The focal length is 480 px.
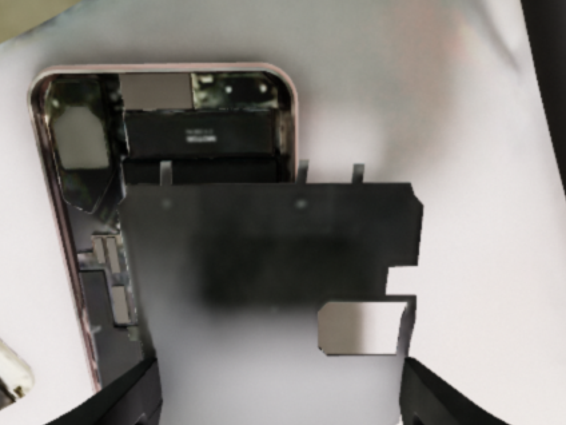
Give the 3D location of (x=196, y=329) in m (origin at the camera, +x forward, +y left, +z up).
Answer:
(0.122, 0.022, -0.030)

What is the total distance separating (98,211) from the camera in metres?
0.161

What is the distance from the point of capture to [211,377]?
0.419 ft

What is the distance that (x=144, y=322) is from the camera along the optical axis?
0.398 feet

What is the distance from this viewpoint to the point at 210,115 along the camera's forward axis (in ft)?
0.479

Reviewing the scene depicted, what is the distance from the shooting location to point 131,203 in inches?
4.31

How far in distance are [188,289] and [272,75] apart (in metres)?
0.068

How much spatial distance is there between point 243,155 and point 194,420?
0.257 ft

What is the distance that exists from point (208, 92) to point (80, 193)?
53mm

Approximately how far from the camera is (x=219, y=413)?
132 mm

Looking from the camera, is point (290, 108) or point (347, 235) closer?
point (347, 235)

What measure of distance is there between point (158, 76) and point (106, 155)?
0.030 metres

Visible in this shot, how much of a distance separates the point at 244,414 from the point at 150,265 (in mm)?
51

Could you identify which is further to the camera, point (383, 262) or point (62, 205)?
point (62, 205)

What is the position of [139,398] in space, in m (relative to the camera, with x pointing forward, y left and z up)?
(0.110, 0.033, -0.043)

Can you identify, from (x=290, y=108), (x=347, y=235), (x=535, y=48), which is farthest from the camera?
(x=535, y=48)

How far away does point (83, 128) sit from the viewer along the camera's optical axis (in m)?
0.147

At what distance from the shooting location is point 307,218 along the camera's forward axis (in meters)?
0.110

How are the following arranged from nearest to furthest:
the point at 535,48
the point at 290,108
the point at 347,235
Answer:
the point at 347,235 < the point at 290,108 < the point at 535,48

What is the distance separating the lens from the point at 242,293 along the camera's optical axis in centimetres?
11.8

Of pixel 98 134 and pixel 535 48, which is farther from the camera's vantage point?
pixel 535 48

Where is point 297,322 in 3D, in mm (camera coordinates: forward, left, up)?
(121, -3, -28)

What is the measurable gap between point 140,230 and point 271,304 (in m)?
0.036
